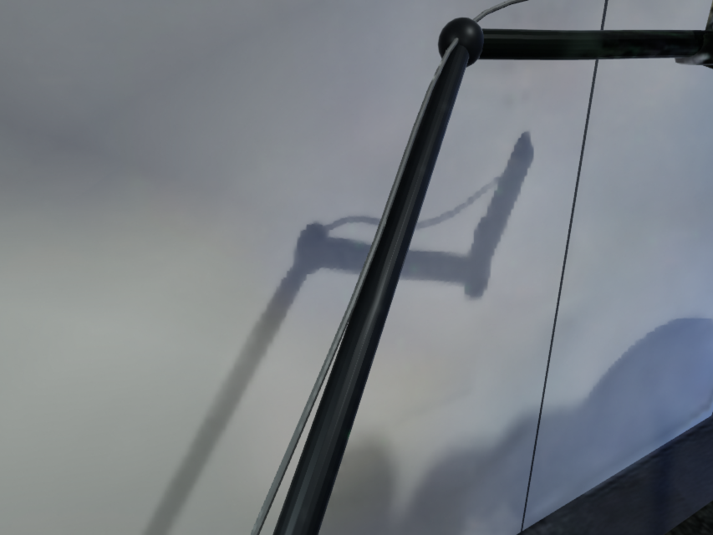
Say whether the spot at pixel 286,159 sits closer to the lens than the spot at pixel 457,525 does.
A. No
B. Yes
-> B.
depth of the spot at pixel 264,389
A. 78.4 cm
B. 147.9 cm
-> A.
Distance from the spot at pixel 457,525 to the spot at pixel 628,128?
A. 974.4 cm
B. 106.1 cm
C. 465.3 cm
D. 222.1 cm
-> B.
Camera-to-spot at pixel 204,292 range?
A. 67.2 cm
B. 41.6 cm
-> A.
